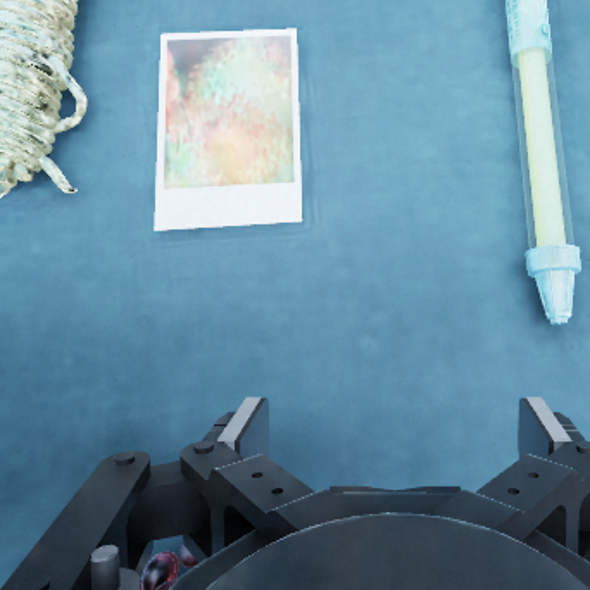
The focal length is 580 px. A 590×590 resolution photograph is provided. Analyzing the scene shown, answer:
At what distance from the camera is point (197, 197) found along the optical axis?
0.374 m

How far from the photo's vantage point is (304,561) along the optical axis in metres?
0.075

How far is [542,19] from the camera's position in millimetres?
344

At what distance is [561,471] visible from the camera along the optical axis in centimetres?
12.7

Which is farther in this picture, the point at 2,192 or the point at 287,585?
the point at 2,192

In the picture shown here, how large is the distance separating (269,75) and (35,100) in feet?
0.461

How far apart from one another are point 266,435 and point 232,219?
192 mm

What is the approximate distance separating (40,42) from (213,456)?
12.34 inches

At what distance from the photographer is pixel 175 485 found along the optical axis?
0.519 feet

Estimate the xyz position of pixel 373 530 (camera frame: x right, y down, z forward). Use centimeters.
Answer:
(1.1, 3.0, 7.7)

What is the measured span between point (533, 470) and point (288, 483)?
5.5cm

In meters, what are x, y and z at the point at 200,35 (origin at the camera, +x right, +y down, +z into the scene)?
(-0.062, -0.178, 0.396)

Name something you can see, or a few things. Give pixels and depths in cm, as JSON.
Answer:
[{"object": "photo card", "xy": [235, 112], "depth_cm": 38.2}]

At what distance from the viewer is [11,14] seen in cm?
36.6

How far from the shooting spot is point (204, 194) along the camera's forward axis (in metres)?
0.374

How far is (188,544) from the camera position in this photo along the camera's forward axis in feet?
0.531

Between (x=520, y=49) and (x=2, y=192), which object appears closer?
(x=520, y=49)
